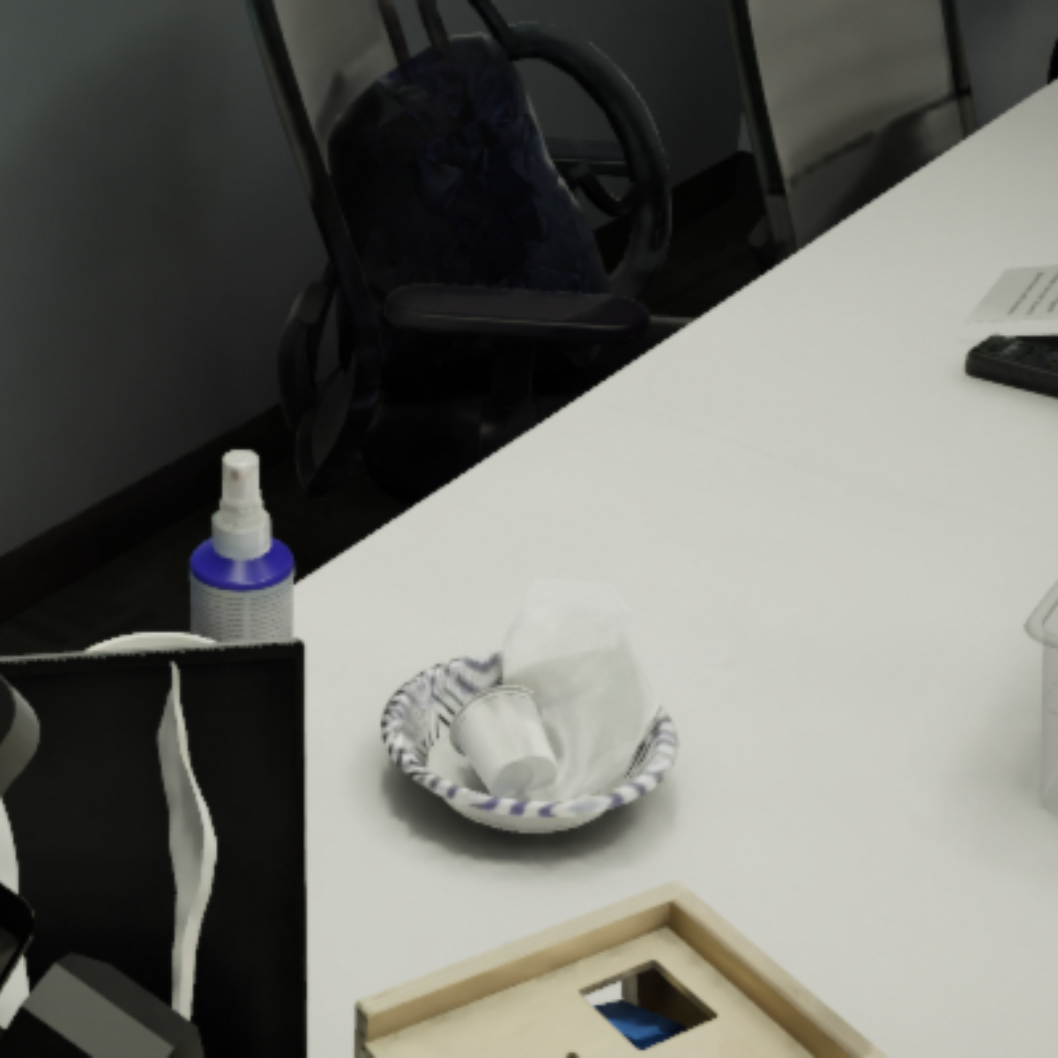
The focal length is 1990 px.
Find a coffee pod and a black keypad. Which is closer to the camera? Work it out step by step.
Coffee pod: at (509, 739), depth ≈ 100.0 cm
Black keypad: at (1022, 355), depth ≈ 149.5 cm
Compare the depths: 100.0 < 149.5
Answer: coffee pod
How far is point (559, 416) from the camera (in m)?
1.448
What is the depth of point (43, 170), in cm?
238.0
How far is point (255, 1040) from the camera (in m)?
0.767
